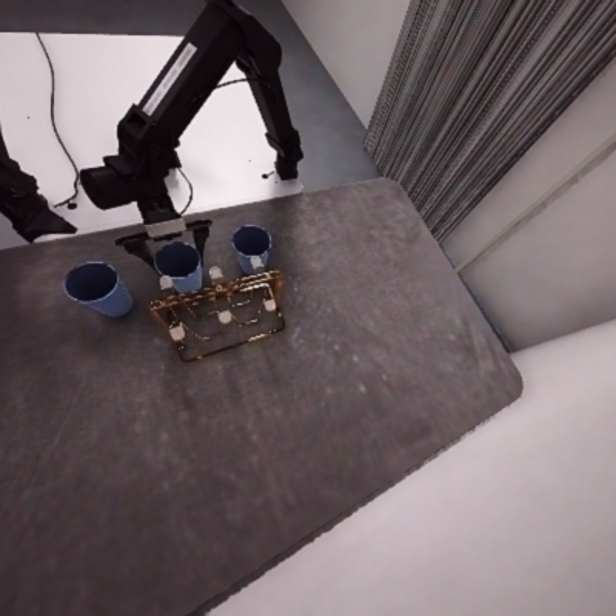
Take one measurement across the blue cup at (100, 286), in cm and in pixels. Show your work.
True span ~ 8.6 cm
Edges: (91, 307), (110, 265)
Apparent span = sqrt((110 - 91)**2 + (307 - 265)**2) = 46 px
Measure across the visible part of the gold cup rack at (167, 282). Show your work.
True span ~ 23.7 cm
Edges: (160, 324), (281, 284)
Apparent span = sqrt((281 - 160)**2 + (324 - 284)**2) = 127 px
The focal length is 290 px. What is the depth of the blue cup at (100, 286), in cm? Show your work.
Depth = focal length * true span / apparent span = 290 * 8.6 / 46 = 54.2 cm
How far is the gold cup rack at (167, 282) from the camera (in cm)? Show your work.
Depth = focal length * true span / apparent span = 290 * 23.7 / 127 = 54.1 cm
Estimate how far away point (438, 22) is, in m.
1.34
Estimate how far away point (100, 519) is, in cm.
49.1
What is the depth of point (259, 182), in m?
0.84
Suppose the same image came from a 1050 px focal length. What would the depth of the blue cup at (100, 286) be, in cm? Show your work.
Depth = focal length * true span / apparent span = 1050 * 8.6 / 46 = 196.3 cm
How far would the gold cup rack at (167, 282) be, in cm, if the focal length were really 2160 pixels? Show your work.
Depth = focal length * true span / apparent span = 2160 * 23.7 / 127 = 403.1 cm
